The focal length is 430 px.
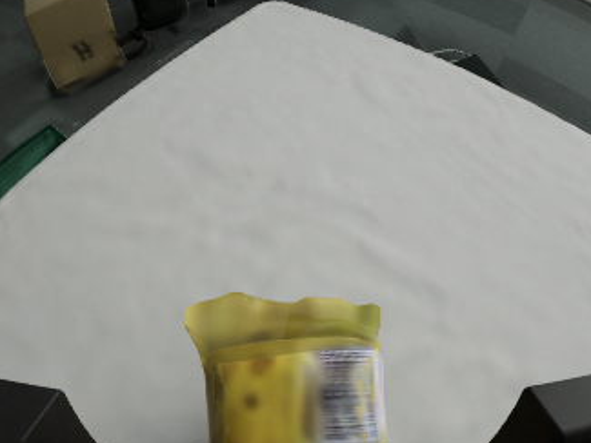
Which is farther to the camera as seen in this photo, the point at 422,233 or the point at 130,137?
the point at 130,137

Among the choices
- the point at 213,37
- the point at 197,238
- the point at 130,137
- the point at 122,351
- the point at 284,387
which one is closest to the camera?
the point at 284,387

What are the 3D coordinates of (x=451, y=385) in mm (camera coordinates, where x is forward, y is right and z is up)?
(296, 121, -126)

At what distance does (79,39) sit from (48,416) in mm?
1885

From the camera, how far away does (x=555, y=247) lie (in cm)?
36.2

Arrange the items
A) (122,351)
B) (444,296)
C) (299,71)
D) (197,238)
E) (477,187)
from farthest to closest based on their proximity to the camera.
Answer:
(299,71) → (477,187) → (197,238) → (444,296) → (122,351)

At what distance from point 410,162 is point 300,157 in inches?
4.38

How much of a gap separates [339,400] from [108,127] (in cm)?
43.0

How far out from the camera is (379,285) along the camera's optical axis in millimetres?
344

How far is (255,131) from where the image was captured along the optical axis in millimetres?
445

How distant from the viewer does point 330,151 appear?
428 mm

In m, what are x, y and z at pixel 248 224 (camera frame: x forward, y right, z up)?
(0.378, -0.042, -0.002)

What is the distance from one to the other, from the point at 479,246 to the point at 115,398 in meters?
0.335

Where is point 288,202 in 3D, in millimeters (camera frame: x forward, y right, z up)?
(392, -7, 18)

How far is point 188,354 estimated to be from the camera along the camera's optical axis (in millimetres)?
311

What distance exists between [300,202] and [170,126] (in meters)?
0.180

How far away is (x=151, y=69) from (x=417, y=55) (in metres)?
1.488

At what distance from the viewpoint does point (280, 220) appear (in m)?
0.380

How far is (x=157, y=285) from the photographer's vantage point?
34.4cm

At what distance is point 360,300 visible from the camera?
0.337 meters

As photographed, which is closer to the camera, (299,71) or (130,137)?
(130,137)

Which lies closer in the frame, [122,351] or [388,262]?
[122,351]

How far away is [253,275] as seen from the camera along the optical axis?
1.148 feet
